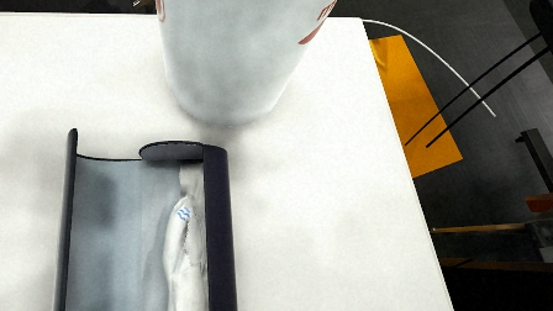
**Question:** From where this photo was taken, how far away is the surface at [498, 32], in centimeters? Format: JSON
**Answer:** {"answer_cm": 154.6}

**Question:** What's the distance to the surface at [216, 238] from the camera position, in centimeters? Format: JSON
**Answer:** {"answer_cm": 17.4}

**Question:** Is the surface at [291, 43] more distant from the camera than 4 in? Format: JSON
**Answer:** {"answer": true}

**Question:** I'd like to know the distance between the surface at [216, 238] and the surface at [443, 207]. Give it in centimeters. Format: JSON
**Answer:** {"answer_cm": 118.2}

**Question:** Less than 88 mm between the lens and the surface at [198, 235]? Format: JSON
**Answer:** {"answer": false}

